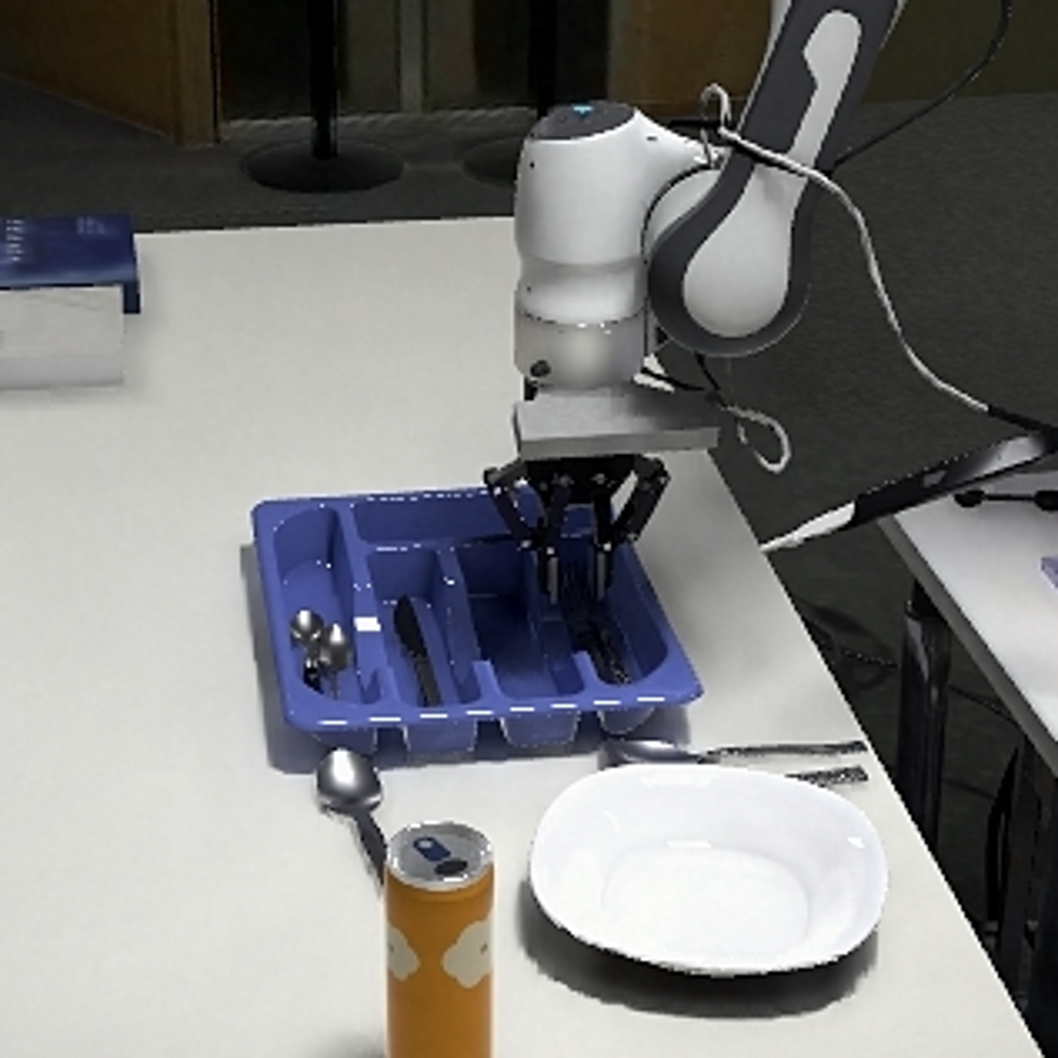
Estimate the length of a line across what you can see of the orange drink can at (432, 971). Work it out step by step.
Actual size ≈ 5.8 cm
Opposite edges: (383, 971), (493, 971)
Size in the image = 493 − 383 = 110 px
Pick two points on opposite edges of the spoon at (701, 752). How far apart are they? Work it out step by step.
Actual size ≈ 17.4 cm
Opposite edges: (608, 752), (863, 752)
Size in the image = 863 − 608 = 255 px
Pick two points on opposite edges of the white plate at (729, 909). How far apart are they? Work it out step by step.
Actual size ≈ 21.3 cm
Opposite edges: (530, 869), (887, 869)
Size in the image = 887 − 530 = 357 px
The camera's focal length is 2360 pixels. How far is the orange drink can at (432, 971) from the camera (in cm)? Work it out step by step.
Depth = focal length × actual size / size in the image = 2360 × 5.8 / 110 = 124.4 cm
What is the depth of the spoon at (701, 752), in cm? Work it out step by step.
Depth = focal length × actual size / size in the image = 2360 × 17.4 / 255 = 161.0 cm
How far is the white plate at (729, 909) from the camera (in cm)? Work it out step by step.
Depth = focal length × actual size / size in the image = 2360 × 21.3 / 357 = 140.8 cm
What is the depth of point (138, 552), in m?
1.892
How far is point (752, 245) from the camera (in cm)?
144.1
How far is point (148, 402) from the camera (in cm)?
216.9
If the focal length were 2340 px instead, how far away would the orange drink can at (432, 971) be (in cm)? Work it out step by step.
Depth = focal length × actual size / size in the image = 2340 × 5.8 / 110 = 123.4 cm
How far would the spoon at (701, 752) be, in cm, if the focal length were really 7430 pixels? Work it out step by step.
Depth = focal length × actual size / size in the image = 7430 × 17.4 / 255 = 507.0 cm
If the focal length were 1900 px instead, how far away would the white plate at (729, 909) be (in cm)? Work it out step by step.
Depth = focal length × actual size / size in the image = 1900 × 21.3 / 357 = 113.4 cm
